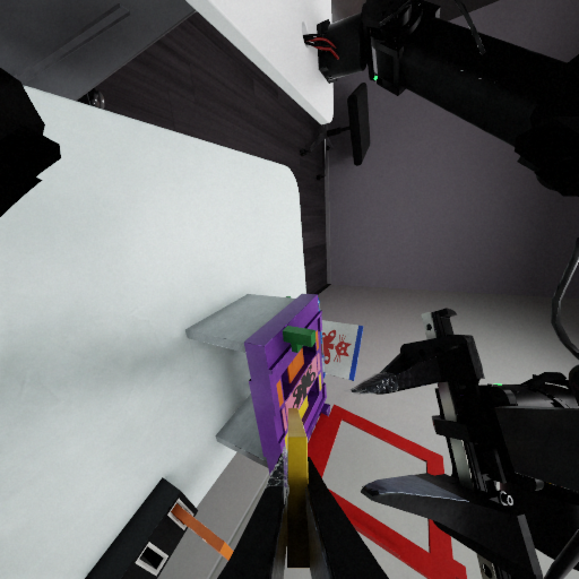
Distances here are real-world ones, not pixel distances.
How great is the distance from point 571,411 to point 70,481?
33.9cm

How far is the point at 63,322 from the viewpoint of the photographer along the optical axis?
0.563 feet

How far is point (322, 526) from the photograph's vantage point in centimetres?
6.1

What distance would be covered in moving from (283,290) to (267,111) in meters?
1.53

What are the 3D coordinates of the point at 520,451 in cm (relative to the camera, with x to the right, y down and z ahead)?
(13.2, 9.2, 12.9)

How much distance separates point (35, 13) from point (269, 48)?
1.245 ft

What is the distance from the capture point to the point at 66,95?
1.680ft

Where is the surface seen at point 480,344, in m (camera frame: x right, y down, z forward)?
(1.059, 0.305, 1.256)

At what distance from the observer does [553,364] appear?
3.446 feet

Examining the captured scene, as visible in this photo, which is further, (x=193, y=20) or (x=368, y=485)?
(x=193, y=20)

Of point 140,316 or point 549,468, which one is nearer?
point 549,468

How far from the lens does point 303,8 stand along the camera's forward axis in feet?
0.97

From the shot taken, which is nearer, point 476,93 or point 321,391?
point 476,93

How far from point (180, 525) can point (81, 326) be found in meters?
0.23

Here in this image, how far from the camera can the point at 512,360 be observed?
1.10 m

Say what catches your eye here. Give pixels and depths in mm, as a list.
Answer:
- craft station (276, 344): 221 mm
- orange rectangular tile (193, 525): 217 mm

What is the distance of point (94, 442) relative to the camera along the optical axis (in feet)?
0.64

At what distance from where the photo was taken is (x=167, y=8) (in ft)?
1.09
